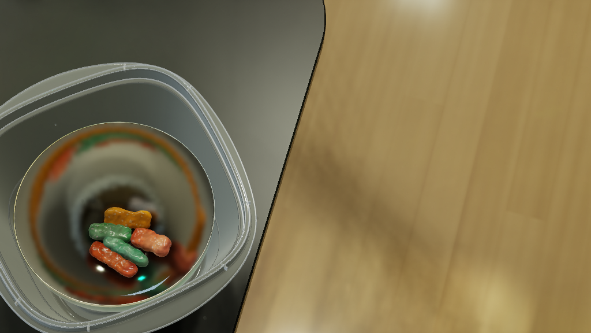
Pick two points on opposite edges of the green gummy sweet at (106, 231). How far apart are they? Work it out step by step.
Actual span ≈ 2.8 cm
Endpoints: (88, 229), (131, 234)
Span in the image = √((131 - 88)² + (234 - 229)²) = 43 px
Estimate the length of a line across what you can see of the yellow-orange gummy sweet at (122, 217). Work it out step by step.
Actual span ≈ 3.0 cm
Endpoints: (104, 215), (150, 221)
Span in the image = √((150 - 104)² + (221 - 215)²) = 46 px
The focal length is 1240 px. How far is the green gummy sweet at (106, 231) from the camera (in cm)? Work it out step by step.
Distance = focal length × actual span / span in the image = 1240 × 2.8 / 43 = 80.7 cm
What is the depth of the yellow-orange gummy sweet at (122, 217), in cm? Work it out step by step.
Distance = focal length × actual span / span in the image = 1240 × 3.0 / 46 = 80.9 cm
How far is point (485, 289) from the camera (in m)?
1.586
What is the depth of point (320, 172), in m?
1.646
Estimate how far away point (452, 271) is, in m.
1.595
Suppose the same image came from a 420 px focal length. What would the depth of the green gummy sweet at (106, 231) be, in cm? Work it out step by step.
Distance = focal length × actual span / span in the image = 420 × 2.8 / 43 = 27.3 cm
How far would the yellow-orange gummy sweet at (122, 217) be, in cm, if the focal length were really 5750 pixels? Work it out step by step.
Distance = focal length × actual span / span in the image = 5750 × 3.0 / 46 = 375.0 cm
